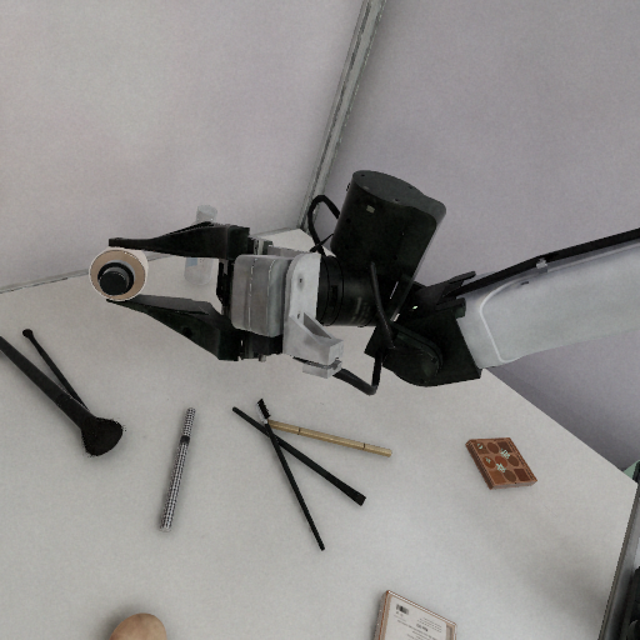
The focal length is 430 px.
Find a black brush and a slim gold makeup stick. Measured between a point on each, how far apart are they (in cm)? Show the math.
Black brush: pixel (311, 464), depth ≈ 46.3 cm
Slim gold makeup stick: pixel (379, 451), depth ≈ 50.4 cm
Offset in the image plane ≈ 7.8 cm
Depth offset = 50.4 - 46.3 = 4.1 cm
Straight-line distance = √(offset in the image plane² + depth offset²) = √(7.8² + 4.1²) = 8.8 cm
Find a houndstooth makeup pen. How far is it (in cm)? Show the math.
Position in the image: (178, 465)
Edge pixels: (164, 532), (184, 443)
Size in the image = √((184 - 164)² + (532 - 443)²) = 91 px
Actual size ≈ 8.5 cm
Distance from the camera = focal length × actual size / size in the image = 430 × 8.5 / 91 = 40.2 cm
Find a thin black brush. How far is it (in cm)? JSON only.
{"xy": [68, 385], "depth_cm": 44.9}
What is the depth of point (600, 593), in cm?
45.7
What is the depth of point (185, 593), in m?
0.346
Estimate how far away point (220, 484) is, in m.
0.424
